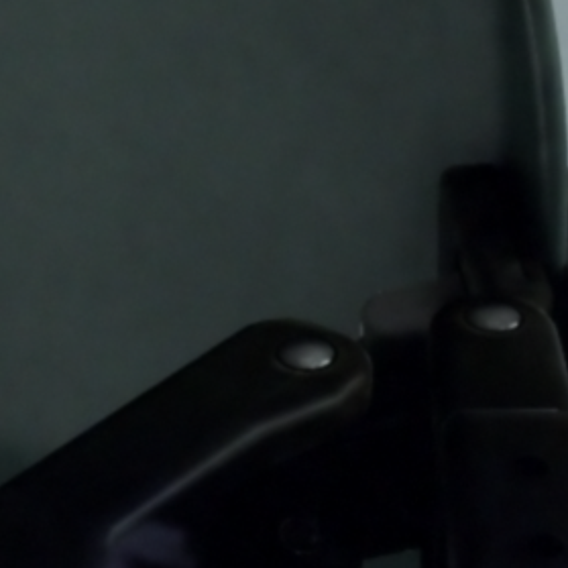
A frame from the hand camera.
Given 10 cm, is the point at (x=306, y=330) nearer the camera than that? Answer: No
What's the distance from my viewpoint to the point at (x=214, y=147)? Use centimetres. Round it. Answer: 19
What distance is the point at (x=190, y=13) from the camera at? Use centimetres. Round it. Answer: 18
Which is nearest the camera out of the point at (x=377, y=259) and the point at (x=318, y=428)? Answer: point at (x=318, y=428)
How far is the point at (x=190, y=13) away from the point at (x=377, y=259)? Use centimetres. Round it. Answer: 4
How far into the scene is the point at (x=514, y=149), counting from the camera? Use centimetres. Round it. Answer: 16
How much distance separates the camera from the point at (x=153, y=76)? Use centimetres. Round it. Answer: 19
